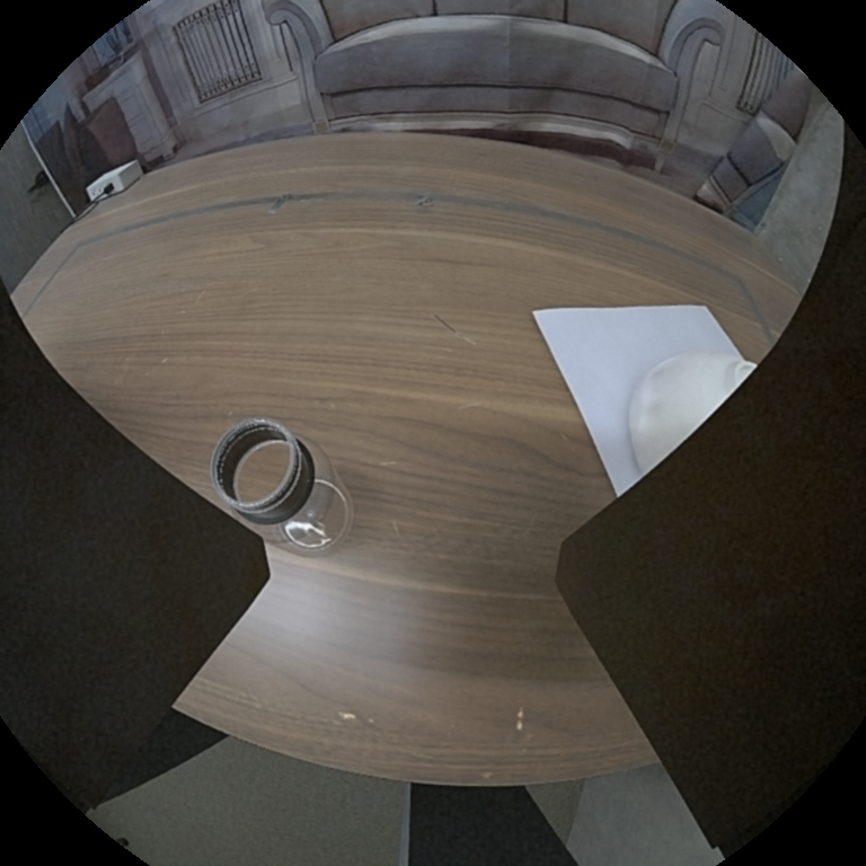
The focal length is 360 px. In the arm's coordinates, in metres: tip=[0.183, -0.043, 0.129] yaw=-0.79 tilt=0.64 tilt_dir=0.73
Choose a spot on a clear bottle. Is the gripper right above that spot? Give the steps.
Clear bottle: pixel (285, 507)
Where the gripper would land: (413, 581)
Gap right in the picture ≈ -0.044 m
Gap up in the picture ≈ 0.020 m
Picture right, in the arm's axes = (cos(yaw), sin(yaw)) = (cos(-0.79), sin(-0.79)) = (0.704, -0.710)
Picture up, in the arm's axes = (-sin(yaw), cos(yaw)) = (0.710, 0.704)
Move = gap right * picture right + gap up * picture up = -0.044 * (0.704, -0.710) + 0.020 * (0.710, 0.704) = (-0.017, 0.045) m
New position = tip + move = (0.183, -0.043) + (-0.017, 0.045) = (0.166, 0.002) m
Length of the move = sqrt((-0.017)^2 + 0.045^2) = 0.048 m
Lined up (within 0.02 m)? 0.048 >= 0.02, so no
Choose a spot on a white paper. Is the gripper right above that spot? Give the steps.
White paper: pixel (603, 354)
Where the gripper would land: (413, 581)
Gap right in the picture ≈ 0.132 m
Gap up in the picture ≈ 0.147 m
Picture right, in the arm's axes = (cos(yaw), sin(yaw)) = (cos(-0.79), sin(-0.79)) = (0.704, -0.710)
Picture up, in the arm's axes = (-sin(yaw), cos(yaw)) = (0.710, 0.704)
Move = gap right * picture right + gap up * picture up = 0.132 * (0.704, -0.710) + 0.147 * (0.710, 0.704) = (0.197, 0.010) m
New position = tip + move = (0.183, -0.043) + (0.197, 0.010) = (0.380, -0.033) m
Length of the move = sqrt(0.197^2 + 0.010^2) = 0.197 m
Lined up (within 0.02 m)? 0.197 >= 0.02, so no
